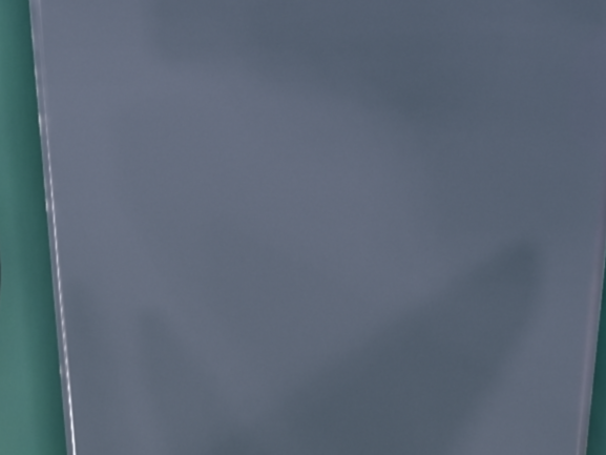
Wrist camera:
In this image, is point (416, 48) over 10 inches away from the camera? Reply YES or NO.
NO

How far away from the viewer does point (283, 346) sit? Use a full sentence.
From the viewpoint of this photo, point (283, 346) is 7.2 inches away.

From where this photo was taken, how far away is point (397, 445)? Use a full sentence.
The camera sees point (397, 445) at a depth of 7.5 inches.

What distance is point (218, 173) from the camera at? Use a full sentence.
The camera is separated from point (218, 173) by 6.8 inches.

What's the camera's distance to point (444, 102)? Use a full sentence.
The range from the camera to point (444, 102) is 6.6 inches.

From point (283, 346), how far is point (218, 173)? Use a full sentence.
The estimated distance from point (218, 173) to point (283, 346) is 1.1 inches.

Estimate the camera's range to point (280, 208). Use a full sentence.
The depth of point (280, 208) is 6.9 inches.

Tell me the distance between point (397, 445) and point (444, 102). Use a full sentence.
A straight line from point (397, 445) to point (444, 102) would be 2.1 inches long.

